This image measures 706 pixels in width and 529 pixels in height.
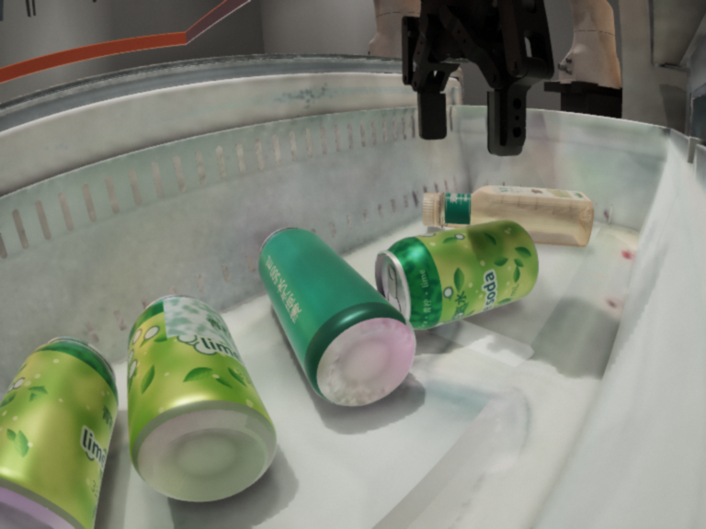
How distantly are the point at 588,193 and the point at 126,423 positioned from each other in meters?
0.56

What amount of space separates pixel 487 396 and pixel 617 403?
0.08 meters

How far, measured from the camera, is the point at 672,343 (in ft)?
0.29

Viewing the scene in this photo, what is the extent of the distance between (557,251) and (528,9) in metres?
0.28

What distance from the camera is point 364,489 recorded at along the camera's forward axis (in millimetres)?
147

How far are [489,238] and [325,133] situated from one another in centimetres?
20.6

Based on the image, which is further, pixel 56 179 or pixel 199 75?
pixel 199 75

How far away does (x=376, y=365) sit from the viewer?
0.19m

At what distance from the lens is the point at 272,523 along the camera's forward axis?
0.431ft

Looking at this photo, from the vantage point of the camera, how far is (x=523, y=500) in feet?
0.41

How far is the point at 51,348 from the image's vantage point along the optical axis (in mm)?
147

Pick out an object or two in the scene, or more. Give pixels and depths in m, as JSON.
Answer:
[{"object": "teal green drink can", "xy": [364, 330], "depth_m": 0.169}]

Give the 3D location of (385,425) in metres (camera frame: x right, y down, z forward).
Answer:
(0.018, 0.087, 0.182)

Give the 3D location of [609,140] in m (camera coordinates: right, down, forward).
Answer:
(0.339, -0.163, 0.378)

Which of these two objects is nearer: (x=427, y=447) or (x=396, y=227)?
(x=427, y=447)

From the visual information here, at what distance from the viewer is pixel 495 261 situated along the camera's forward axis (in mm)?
233

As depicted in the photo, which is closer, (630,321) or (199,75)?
(630,321)

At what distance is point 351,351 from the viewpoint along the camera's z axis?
17.9cm
